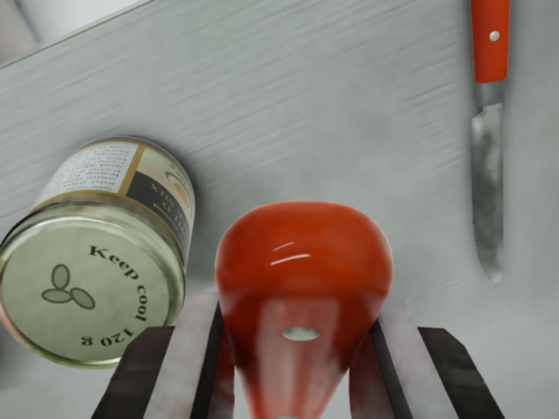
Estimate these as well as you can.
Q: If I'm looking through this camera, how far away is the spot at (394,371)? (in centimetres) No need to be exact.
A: Depth: 6 cm.
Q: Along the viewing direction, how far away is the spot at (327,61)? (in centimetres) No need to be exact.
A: Roughly 28 cm.
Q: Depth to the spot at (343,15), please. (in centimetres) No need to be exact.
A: Roughly 27 cm.
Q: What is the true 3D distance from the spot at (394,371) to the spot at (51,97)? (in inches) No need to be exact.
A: Estimated: 10 in.
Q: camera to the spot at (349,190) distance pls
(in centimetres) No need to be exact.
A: The camera is 31 cm from the spot at (349,190).
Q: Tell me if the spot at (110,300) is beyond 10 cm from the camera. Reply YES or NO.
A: YES
